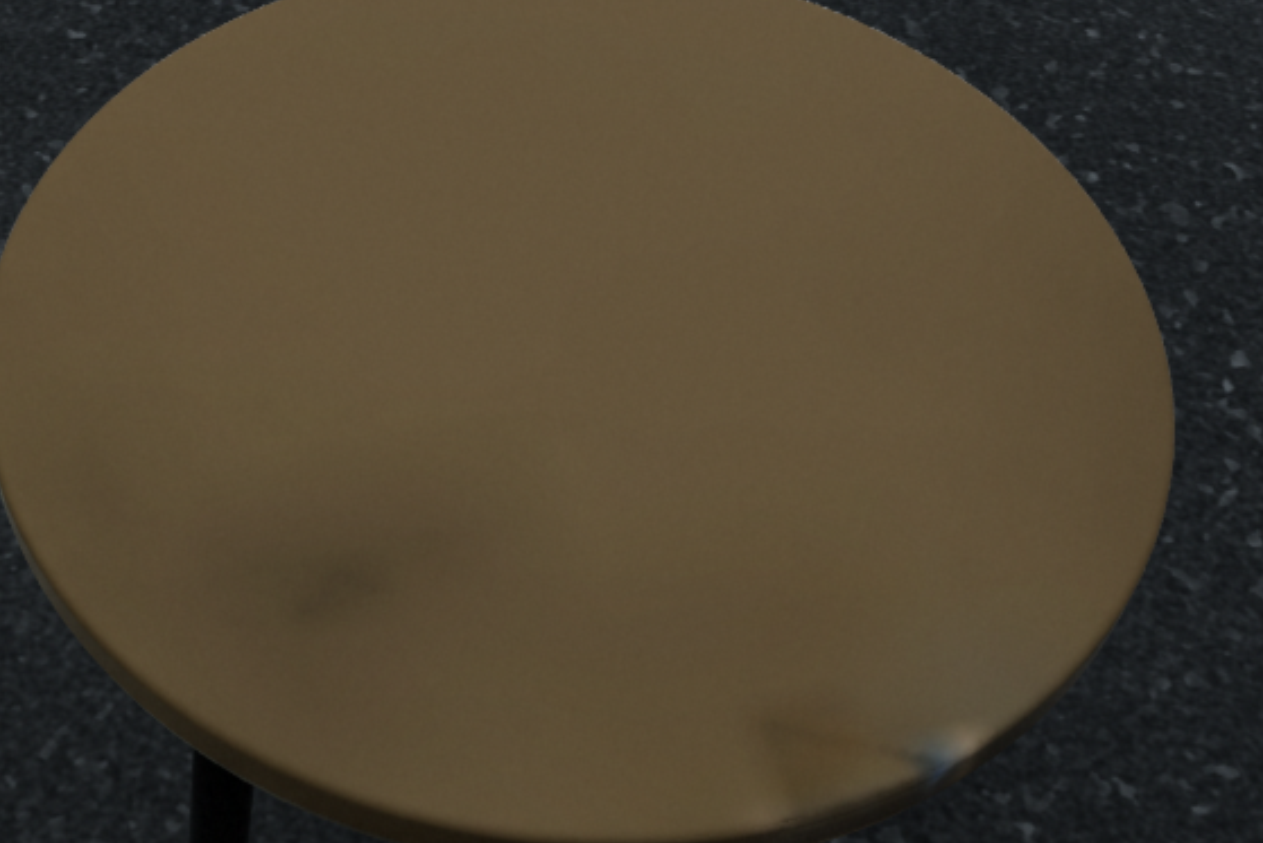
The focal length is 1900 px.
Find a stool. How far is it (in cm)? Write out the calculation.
Pixel: (502, 401)
Edge pixels: (18, 542), (1153, 542)
Apparent size = 1153 - 18 = 1135 px
Real size ≈ 28.9 cm
Distance from the camera = focal length × real size / apparent size = 1900 × 28.9 / 1135 = 48.4 cm
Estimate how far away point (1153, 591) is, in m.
1.025
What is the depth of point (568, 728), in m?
0.448
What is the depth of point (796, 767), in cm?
44.3
